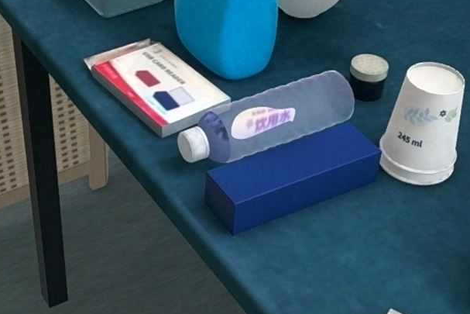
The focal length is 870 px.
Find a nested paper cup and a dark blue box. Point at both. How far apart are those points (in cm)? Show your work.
Nested paper cup: pixel (416, 147), depth ≈ 82.3 cm
Dark blue box: pixel (232, 188), depth ≈ 76.9 cm
Offset in the image plane ≈ 17.8 cm
Depth offset = 82.3 − 76.9 = 5.4 cm
Total distance = √(offset in the image plane² + depth offset²) = √(17.8² + 5.4²) = 18.6 cm
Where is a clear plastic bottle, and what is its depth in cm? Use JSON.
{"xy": [279, 125], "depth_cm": 84.4}
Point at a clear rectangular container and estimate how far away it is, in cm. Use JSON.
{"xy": [112, 3], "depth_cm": 105.1}
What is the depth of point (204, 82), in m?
0.939
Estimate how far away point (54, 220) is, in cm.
155.6
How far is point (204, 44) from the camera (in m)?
0.964
